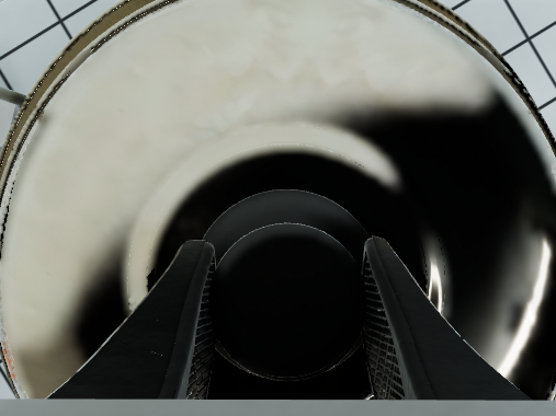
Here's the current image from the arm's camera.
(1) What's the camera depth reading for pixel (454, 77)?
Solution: 16.5 centimetres
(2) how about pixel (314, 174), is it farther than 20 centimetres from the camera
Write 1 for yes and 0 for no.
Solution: 0
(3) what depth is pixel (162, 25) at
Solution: 17.0 centimetres
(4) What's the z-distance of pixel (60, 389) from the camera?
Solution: 9.0 centimetres
